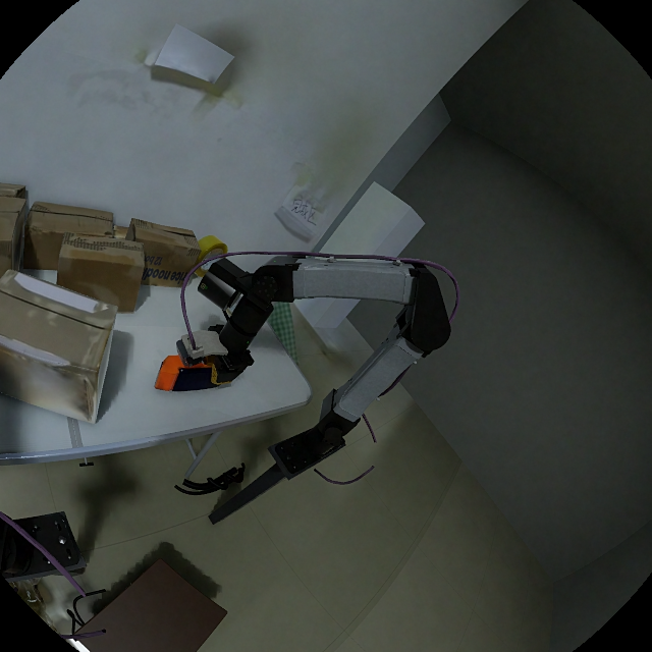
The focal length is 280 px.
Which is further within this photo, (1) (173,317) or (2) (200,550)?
(2) (200,550)

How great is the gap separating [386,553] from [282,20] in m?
2.250

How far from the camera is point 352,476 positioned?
61.32 inches

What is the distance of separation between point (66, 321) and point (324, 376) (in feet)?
6.598

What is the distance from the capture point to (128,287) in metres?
0.491

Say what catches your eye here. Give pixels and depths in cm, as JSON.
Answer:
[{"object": "cardboard box", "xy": [41, 357], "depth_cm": 21.8}]

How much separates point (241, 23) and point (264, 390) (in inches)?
36.62

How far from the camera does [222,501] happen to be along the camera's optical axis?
0.985m

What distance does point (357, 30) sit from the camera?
50.1 centimetres

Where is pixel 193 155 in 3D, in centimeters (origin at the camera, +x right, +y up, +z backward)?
(-36.1, 46.4, -60.9)

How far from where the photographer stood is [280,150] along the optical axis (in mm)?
752

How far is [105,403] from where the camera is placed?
0.364 meters

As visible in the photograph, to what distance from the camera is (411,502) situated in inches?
64.38

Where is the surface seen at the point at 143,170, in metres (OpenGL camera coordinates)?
(-0.480, 0.407, -0.551)

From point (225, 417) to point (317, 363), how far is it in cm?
177.6

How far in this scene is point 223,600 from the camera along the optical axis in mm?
631

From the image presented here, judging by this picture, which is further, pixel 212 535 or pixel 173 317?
pixel 212 535
